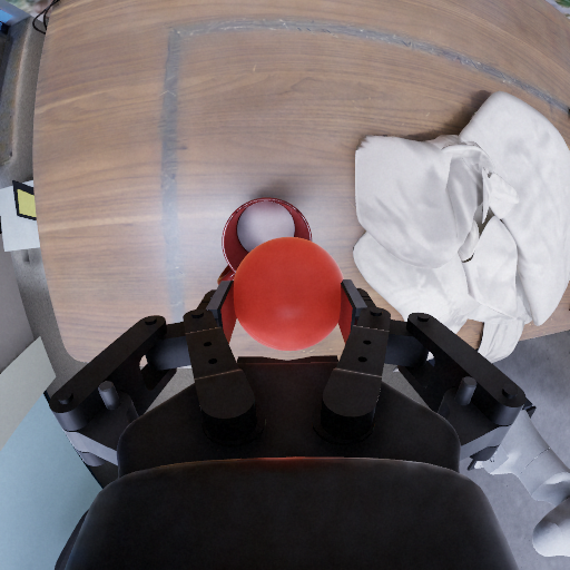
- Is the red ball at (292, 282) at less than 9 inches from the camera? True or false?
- True.
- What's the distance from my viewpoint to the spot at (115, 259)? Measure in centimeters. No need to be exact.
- About 34 centimeters.
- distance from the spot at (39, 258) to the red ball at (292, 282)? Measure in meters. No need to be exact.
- About 1.64 meters.
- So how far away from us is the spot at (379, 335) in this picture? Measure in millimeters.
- About 86 millimeters.
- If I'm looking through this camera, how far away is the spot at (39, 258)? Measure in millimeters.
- About 1148 millimeters.
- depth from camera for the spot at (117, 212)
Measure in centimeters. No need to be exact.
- About 32 centimeters.
